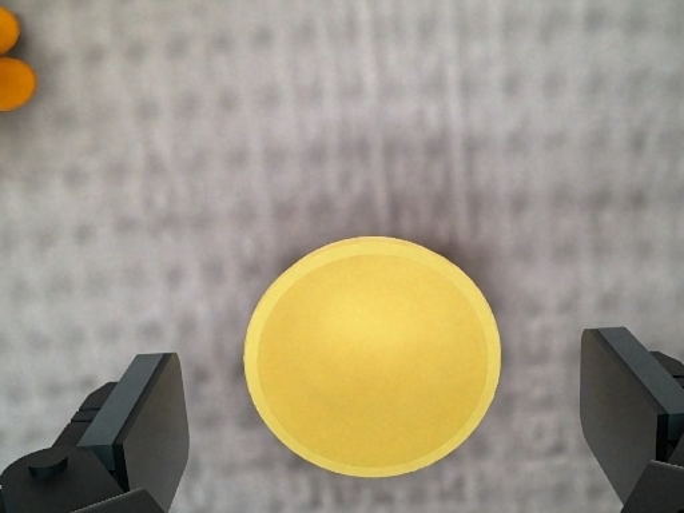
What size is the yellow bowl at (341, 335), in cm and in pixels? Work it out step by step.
Physical span ≈ 4.9 cm
Edges: (285, 444), (460, 269)
Span in pixels = √((460 - 285)² + (444 - 269)²) = 247 px
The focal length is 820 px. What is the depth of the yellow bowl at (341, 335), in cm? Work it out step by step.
Distance = focal length × physical span / span in pixels = 820 × 4.9 / 247 = 16.3 cm
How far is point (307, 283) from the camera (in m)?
0.167
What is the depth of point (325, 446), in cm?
16.5
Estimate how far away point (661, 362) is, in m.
0.138
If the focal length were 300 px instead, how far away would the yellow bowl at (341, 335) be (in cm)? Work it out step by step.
Distance = focal length × physical span / span in pixels = 300 × 4.9 / 247 = 6.0 cm
